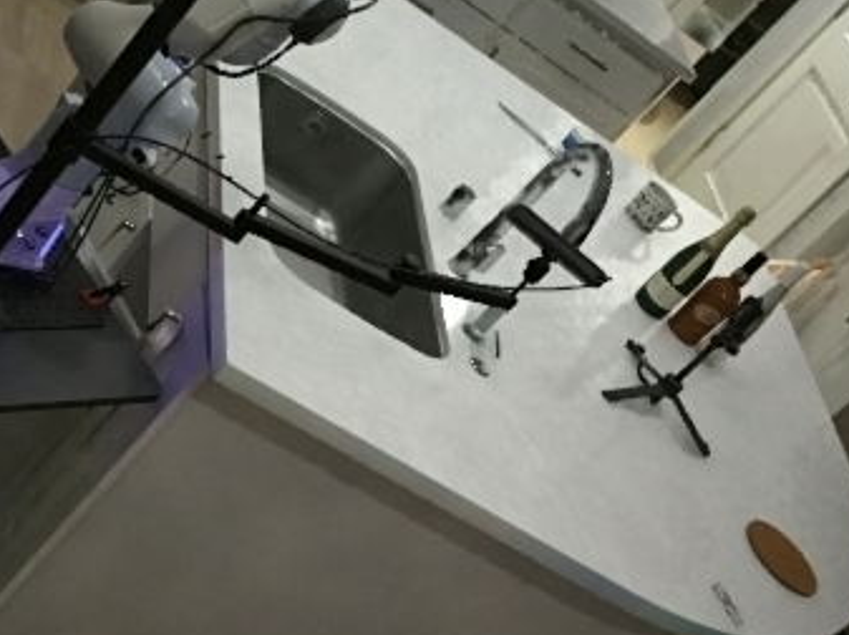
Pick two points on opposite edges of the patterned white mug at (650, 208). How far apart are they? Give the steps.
Actual span: about 13.2 cm
Endpoints: (636, 194), (673, 231)
Apparent span = sqrt((673 - 636)^2 + (231 - 194)^2) = 52 px
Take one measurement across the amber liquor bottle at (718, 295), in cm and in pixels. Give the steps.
Actual span: about 26.2 cm
Endpoints: (677, 337), (763, 252)
Apparent span = sqrt((763 - 677)^2 + (337 - 252)^2) = 121 px
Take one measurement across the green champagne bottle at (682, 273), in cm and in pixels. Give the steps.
Actual span: about 31.6 cm
Endpoints: (645, 311), (749, 206)
Apparent span = sqrt((749 - 645)^2 + (311 - 206)^2) = 148 px
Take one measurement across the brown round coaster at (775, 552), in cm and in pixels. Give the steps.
Actual span: about 17.8 cm
Endpoints: (748, 525), (814, 591)
Apparent span = sqrt((814 - 748)^2 + (591 - 525)^2) = 93 px
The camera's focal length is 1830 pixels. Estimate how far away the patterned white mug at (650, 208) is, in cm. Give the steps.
Depth = focal length * actual span / apparent span = 1830 * 13.2 / 52 = 464.5 cm
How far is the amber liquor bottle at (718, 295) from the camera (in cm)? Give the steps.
Depth = focal length * actual span / apparent span = 1830 * 26.2 / 121 = 396.2 cm
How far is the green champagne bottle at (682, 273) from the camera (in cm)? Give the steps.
Depth = focal length * actual span / apparent span = 1830 * 31.6 / 148 = 390.7 cm
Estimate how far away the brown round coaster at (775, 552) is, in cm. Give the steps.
Depth = focal length * actual span / apparent span = 1830 * 17.8 / 93 = 350.3 cm
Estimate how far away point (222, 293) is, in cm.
288.2
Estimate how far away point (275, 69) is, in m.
3.654
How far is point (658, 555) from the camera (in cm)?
323.0
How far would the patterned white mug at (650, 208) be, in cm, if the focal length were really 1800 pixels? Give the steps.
Depth = focal length * actual span / apparent span = 1800 * 13.2 / 52 = 456.9 cm
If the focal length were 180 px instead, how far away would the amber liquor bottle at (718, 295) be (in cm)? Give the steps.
Depth = focal length * actual span / apparent span = 180 * 26.2 / 121 = 39.0 cm
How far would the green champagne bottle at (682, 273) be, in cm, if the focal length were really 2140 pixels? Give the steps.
Depth = focal length * actual span / apparent span = 2140 * 31.6 / 148 = 456.9 cm
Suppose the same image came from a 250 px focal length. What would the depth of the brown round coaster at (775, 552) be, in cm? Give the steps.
Depth = focal length * actual span / apparent span = 250 * 17.8 / 93 = 47.8 cm
